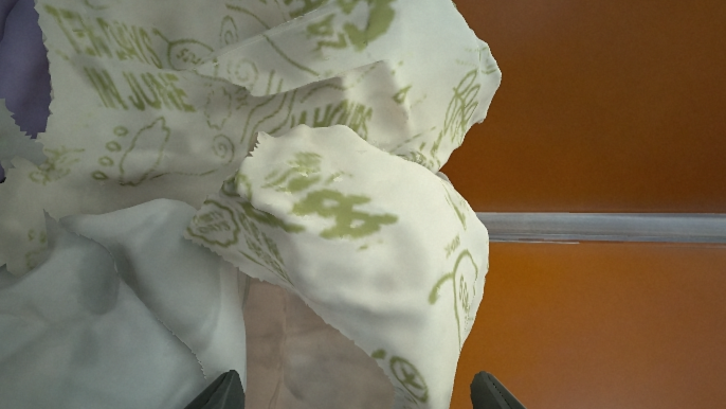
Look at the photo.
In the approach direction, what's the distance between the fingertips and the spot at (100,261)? 2.2 cm
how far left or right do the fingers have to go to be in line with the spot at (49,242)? 10.2 cm to the left
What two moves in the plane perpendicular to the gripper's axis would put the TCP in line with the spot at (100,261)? 8.3 cm to the left, then 3.5 cm up
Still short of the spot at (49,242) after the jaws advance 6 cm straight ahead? no
